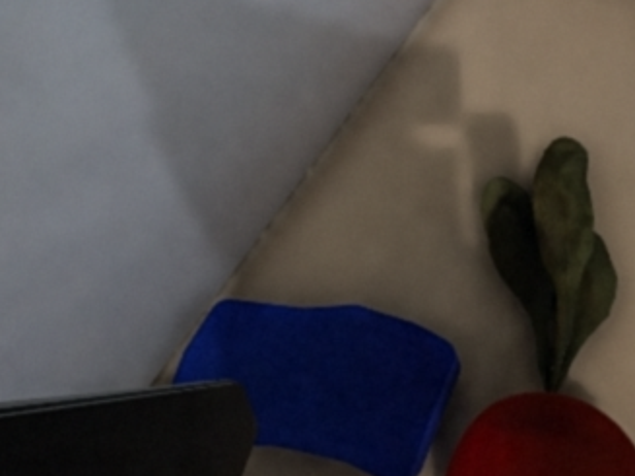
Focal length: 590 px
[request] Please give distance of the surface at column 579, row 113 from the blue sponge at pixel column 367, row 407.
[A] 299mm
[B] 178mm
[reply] B
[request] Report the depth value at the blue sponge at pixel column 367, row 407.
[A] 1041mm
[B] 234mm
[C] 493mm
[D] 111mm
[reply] B
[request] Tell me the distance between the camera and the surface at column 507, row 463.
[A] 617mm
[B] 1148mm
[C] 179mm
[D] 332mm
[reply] C
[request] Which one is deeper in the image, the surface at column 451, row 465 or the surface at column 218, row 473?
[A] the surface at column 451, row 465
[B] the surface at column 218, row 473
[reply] A
